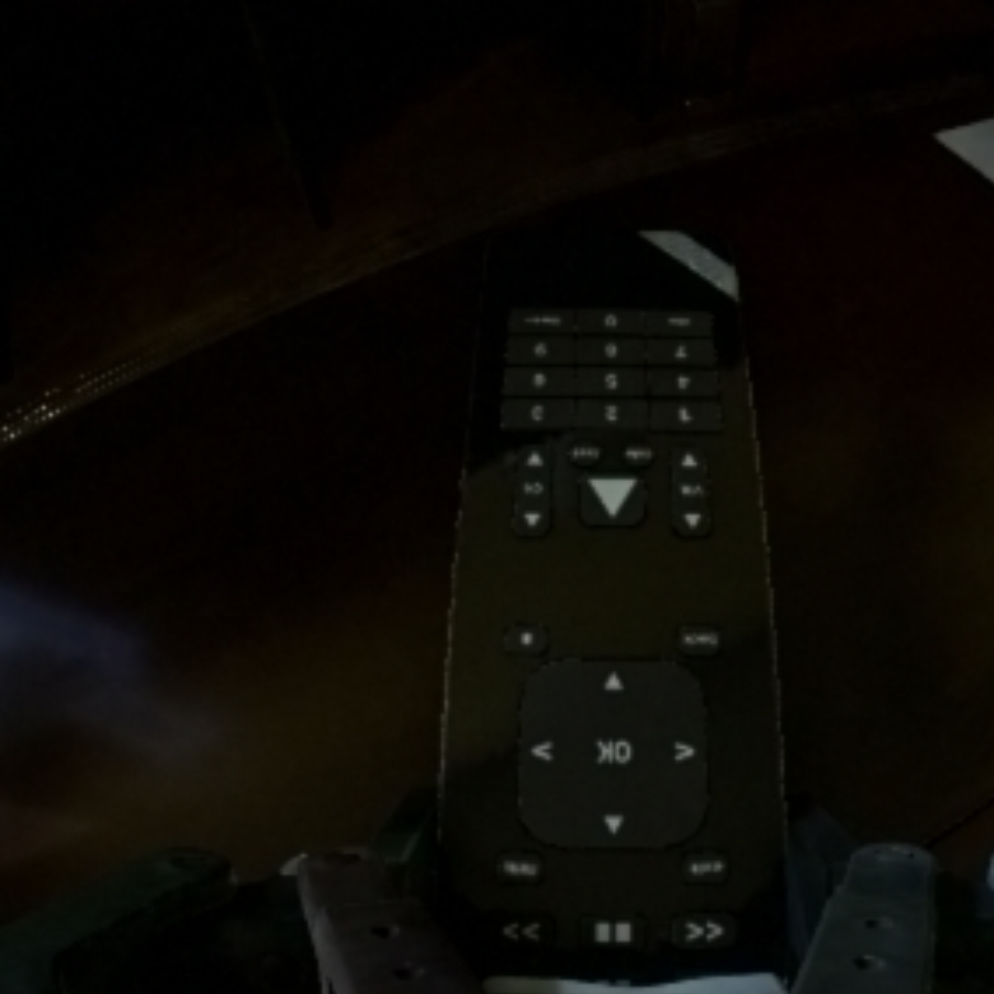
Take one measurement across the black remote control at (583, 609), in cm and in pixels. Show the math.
Real span: about 5.5 cm
Edge pixels: (451, 609), (772, 609)
Apparent span = 772 - 451 = 321 px
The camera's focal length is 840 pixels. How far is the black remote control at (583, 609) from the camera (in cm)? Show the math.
Depth = focal length * real span / apparent span = 840 * 5.5 / 321 = 14.4 cm
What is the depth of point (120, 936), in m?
0.074
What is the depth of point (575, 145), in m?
0.268
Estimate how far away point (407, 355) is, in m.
0.238
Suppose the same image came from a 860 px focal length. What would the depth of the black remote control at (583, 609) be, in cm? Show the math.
Depth = focal length * real span / apparent span = 860 * 5.5 / 321 = 14.7 cm
